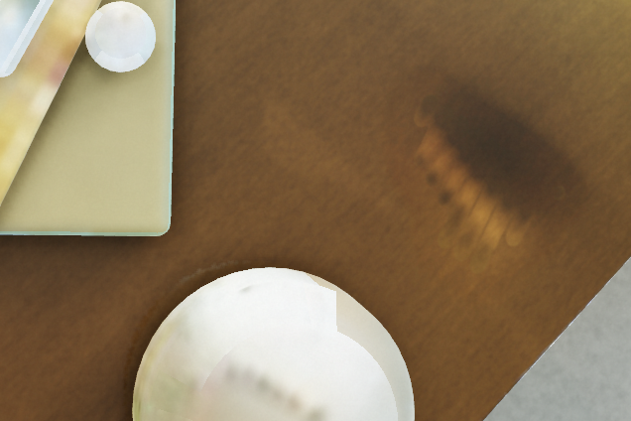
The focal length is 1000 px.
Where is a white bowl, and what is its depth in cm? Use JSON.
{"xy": [241, 392], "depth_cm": 52.5}
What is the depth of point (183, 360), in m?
0.537
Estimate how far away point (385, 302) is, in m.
0.621
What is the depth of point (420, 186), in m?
0.624
